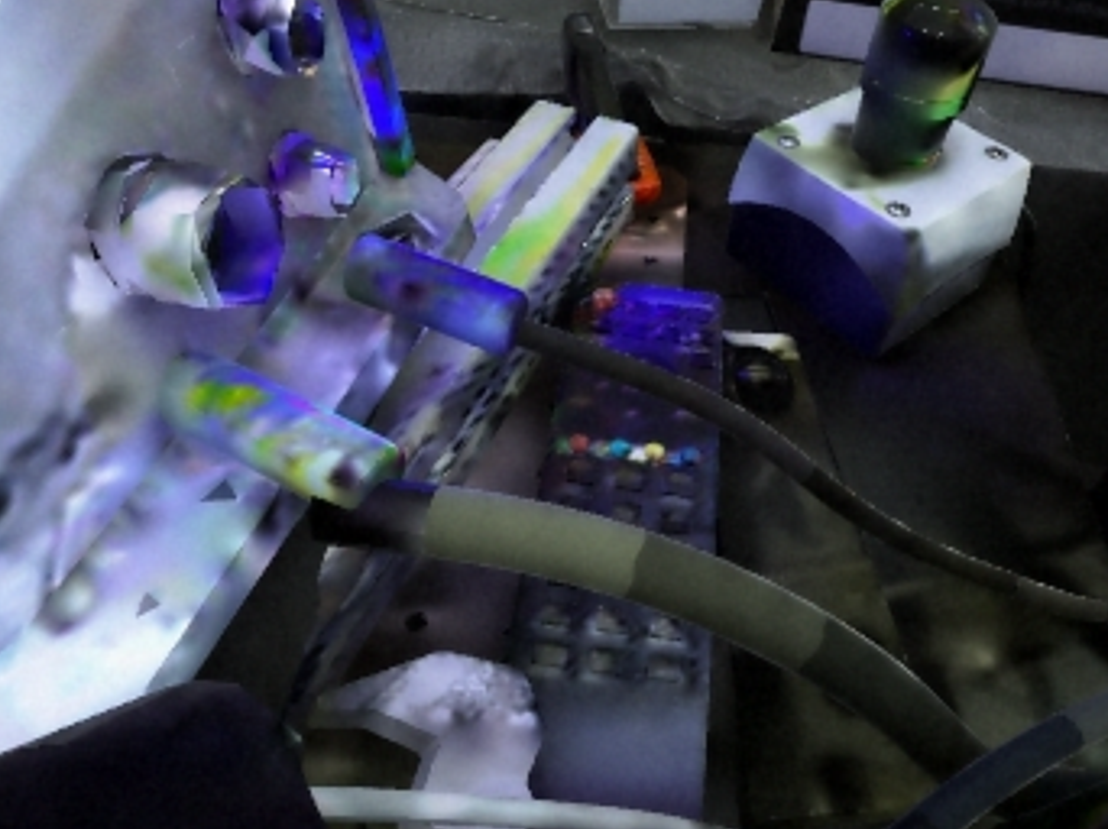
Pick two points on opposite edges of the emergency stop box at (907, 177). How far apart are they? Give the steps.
Physical span ≈ 8.4 cm
Edge pixels: (826, 100), (992, 258)
Apparent span = √((992 - 826)² + (258 - 100)²) = 229 px
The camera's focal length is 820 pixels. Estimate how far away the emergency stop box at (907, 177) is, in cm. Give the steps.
Distance = focal length · physical span / apparent span = 820 · 8.4 / 229 = 30.1 cm
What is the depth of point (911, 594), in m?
0.238
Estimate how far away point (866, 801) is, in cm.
18.7
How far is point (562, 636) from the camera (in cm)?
19.0
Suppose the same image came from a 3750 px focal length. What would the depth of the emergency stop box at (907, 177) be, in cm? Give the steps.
Distance = focal length · physical span / apparent span = 3750 · 8.4 / 229 = 137.6 cm
